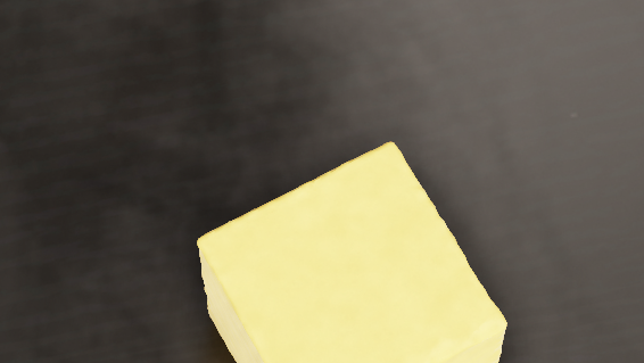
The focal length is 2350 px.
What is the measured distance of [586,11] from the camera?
41.3 centimetres

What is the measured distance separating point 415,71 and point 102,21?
0.06 meters

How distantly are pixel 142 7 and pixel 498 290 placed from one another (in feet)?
0.27

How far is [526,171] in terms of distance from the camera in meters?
0.40

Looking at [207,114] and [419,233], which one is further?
[207,114]

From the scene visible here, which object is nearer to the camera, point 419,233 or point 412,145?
point 419,233

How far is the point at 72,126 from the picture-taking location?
405mm

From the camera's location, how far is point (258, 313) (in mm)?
355

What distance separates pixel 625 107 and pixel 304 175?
2.24 inches

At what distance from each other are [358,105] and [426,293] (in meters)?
0.06

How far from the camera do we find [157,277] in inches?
15.53

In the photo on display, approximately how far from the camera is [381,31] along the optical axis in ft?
1.35

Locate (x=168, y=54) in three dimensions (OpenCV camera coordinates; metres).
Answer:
(-0.027, -0.022, 0.410)

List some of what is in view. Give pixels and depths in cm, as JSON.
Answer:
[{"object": "yellow cube", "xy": [368, 300], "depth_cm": 35.5}]

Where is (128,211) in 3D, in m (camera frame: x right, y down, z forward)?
(-0.033, 0.005, 0.399)

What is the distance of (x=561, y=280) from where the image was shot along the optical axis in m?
0.39

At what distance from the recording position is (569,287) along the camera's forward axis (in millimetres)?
393
